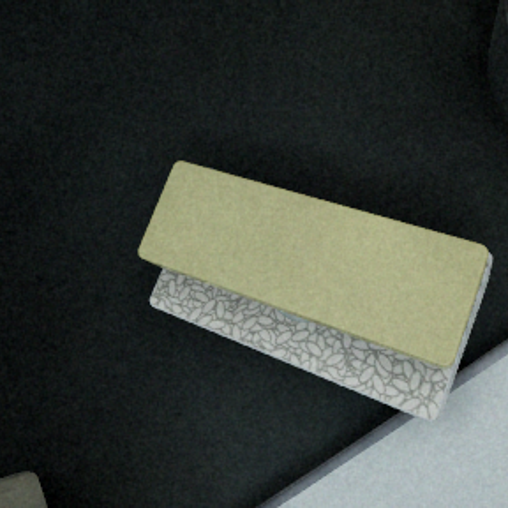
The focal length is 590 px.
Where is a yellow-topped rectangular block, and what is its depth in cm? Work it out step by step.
Position in the image: (223, 244)
Edges: (157, 205), (472, 310)
Size in pixels = sqrt((472 - 157)**2 + (310 - 205)**2) = 332 px
Real size ~ 7.1 cm
Distance = focal length * real size / size in pixels = 590 * 7.1 / 332 = 12.6 cm
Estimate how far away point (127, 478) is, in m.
0.160
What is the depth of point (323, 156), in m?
0.162
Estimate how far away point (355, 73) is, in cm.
16.4
